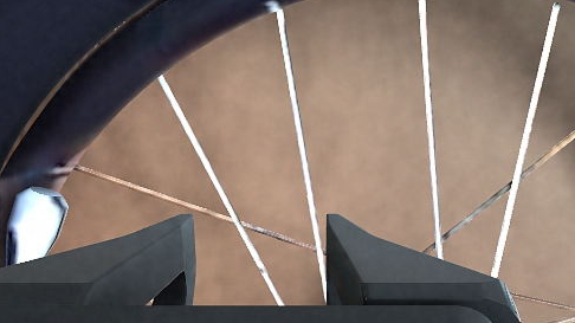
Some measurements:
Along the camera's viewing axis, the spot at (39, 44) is 267 millimetres out.
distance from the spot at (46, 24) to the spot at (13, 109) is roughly 33 millimetres
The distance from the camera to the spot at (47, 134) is 285 millimetres.
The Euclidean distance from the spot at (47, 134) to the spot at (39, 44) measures 32 millimetres.
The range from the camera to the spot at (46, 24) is 264 millimetres.
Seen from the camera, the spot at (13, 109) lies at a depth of 280 millimetres.
